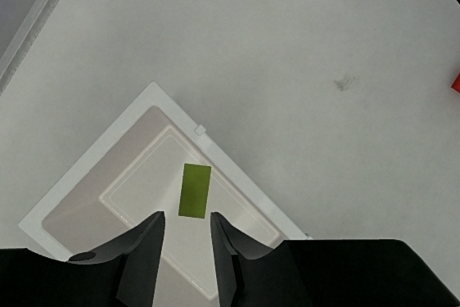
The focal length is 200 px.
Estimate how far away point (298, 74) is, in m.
0.197
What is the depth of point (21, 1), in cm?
23.2
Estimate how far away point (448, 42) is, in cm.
19.8
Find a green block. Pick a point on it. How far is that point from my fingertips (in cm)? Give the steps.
Where the fingertips would meet: at (187, 212), depth ≈ 14.2 cm
Green block: at (191, 184), depth ≈ 19.0 cm
Forward = object depth - fingertip depth = 19.0 - 14.2 = 4.8 cm
Right of the fingertips ≈ 0.1 cm
Down from the fingertips ≈ -1.7 cm
Total distance = √(forward² + right² + down²) = √(4.8² + 0.1² + (-1.7)²) = 5.1 cm
